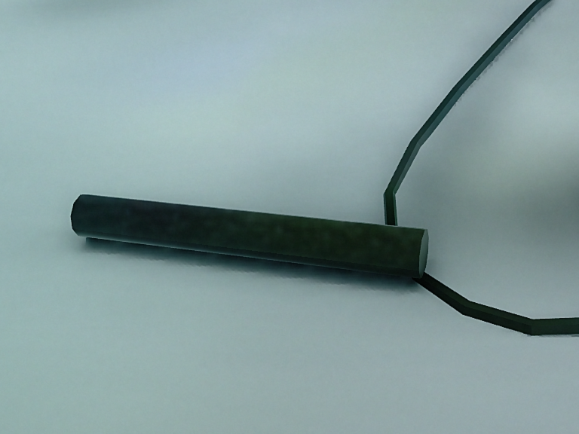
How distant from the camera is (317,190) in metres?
0.263

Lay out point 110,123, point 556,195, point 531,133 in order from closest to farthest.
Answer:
point 556,195, point 531,133, point 110,123

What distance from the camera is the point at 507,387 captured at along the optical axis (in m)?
0.192

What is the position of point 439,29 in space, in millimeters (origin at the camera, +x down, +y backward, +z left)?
(-79, -340, -63)

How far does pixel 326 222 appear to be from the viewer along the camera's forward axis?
22.7 centimetres

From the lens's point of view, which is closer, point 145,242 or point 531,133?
point 145,242

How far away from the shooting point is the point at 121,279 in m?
0.241

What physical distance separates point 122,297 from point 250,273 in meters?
0.038

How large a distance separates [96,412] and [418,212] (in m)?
0.111

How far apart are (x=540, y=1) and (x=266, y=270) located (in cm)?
18.4

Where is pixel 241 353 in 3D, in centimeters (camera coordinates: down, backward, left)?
(3.6, -21.1, 1.3)

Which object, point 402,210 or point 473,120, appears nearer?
point 402,210

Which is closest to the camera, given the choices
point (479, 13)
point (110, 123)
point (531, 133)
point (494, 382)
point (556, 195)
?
point (494, 382)

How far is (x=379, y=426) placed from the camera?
188 millimetres

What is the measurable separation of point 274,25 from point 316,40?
0.090ft

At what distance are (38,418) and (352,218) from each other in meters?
0.108

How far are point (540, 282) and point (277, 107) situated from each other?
0.130 m

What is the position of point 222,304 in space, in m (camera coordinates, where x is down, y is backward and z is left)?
(0.025, -0.226, 0.019)

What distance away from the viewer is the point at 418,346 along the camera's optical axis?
0.674 ft

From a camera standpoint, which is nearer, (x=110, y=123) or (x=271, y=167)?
(x=271, y=167)

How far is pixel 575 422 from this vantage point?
18.2 centimetres

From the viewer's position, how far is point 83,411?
20.2cm

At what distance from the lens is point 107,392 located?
0.206m
